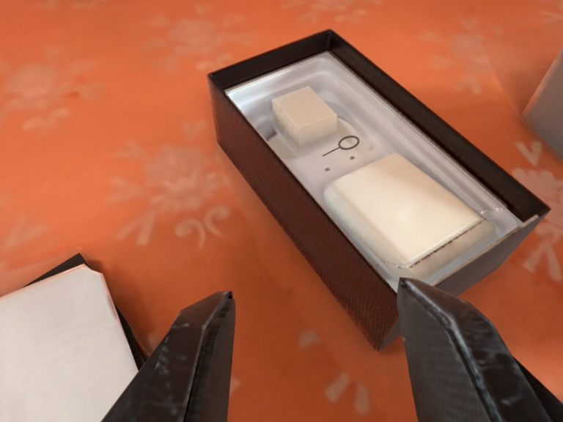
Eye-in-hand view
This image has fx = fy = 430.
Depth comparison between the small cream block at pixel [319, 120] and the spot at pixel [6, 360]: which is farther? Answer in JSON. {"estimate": "small cream block at pixel [319, 120]"}
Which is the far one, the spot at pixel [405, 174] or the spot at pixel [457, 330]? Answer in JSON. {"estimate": "spot at pixel [405, 174]"}
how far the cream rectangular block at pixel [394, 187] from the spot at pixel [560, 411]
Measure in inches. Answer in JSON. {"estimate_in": 7.1}
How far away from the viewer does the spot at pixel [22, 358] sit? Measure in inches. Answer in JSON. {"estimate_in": 8.1}
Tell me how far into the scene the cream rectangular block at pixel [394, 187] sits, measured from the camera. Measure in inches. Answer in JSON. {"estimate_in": 9.3}
